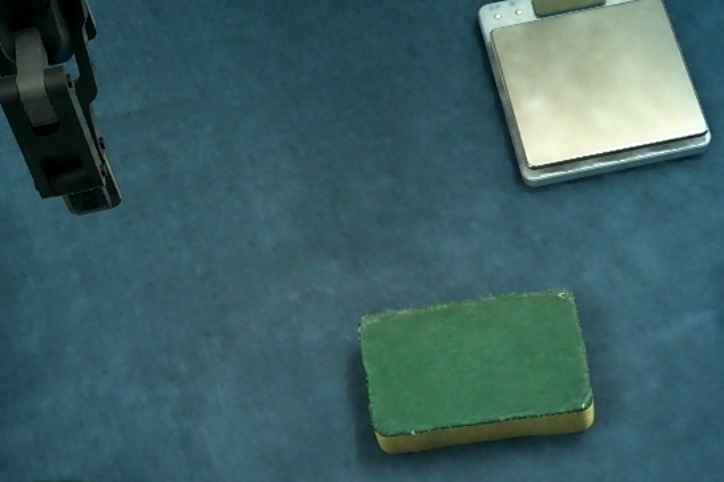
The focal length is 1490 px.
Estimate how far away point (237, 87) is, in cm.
84.8
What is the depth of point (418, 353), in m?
0.725
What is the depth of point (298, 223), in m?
0.801
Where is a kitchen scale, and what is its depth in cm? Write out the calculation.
Position in the image: (556, 84)
Edges: (500, 97), (684, 59)
Size in the image = √((684 − 500)² + (97 − 59)²) = 188 px
Actual size ≈ 10.2 cm
Distance = focal length × actual size / size in the image = 1490 × 10.2 / 188 = 80.8 cm
